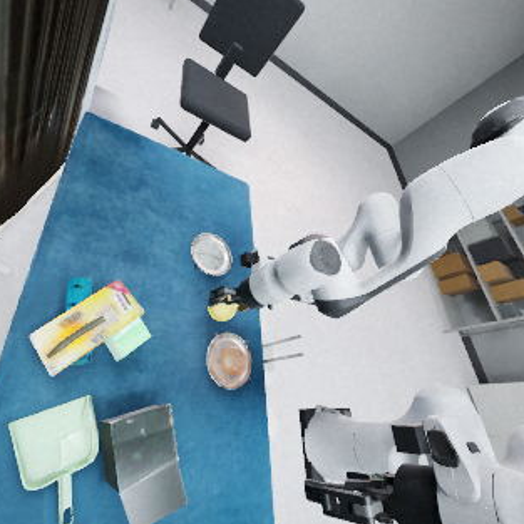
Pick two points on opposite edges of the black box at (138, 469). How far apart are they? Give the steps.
Physical span ~ 12.1 cm
Edge pixels: (105, 475), (177, 463)
Span in the image = sqrt((177 - 105)**2 + (475 - 463)**2) = 73 px
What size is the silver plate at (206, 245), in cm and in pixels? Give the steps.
Physical span ~ 13.7 cm
Edge pixels: (195, 237), (227, 270)
Span in the image = sqrt((227 - 195)**2 + (270 - 237)**2) = 46 px
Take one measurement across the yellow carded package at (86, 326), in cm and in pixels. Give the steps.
Physical span ~ 8.8 cm
Edge pixels: (73, 308), (98, 344)
Span in the image = sqrt((98 - 73)**2 + (344 - 308)**2) = 44 px
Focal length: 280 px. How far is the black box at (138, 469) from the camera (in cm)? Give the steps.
Depth = focal length * physical span / span in the image = 280 * 12.1 / 73 = 46.4 cm
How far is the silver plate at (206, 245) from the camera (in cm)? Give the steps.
Depth = focal length * physical span / span in the image = 280 * 13.7 / 46 = 83.4 cm
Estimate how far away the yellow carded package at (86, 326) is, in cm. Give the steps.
Depth = focal length * physical span / span in the image = 280 * 8.8 / 44 = 56.0 cm
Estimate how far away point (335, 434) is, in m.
0.711
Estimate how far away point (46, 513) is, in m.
0.452
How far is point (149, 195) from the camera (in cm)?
81.7
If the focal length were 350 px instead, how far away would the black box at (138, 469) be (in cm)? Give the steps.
Depth = focal length * physical span / span in the image = 350 * 12.1 / 73 = 58.0 cm
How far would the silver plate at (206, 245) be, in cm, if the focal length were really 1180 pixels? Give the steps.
Depth = focal length * physical span / span in the image = 1180 * 13.7 / 46 = 351.4 cm
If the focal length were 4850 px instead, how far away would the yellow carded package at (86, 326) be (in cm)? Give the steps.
Depth = focal length * physical span / span in the image = 4850 * 8.8 / 44 = 970.0 cm
